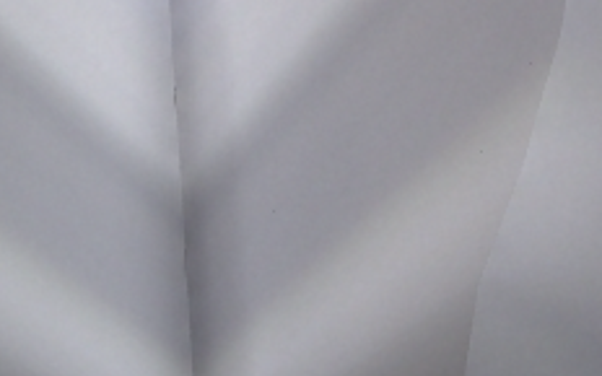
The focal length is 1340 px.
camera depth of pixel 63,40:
0.085 meters
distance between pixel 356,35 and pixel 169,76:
0.027 meters
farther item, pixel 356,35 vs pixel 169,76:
pixel 169,76
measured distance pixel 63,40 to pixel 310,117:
0.019 meters
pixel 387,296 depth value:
0.065 meters
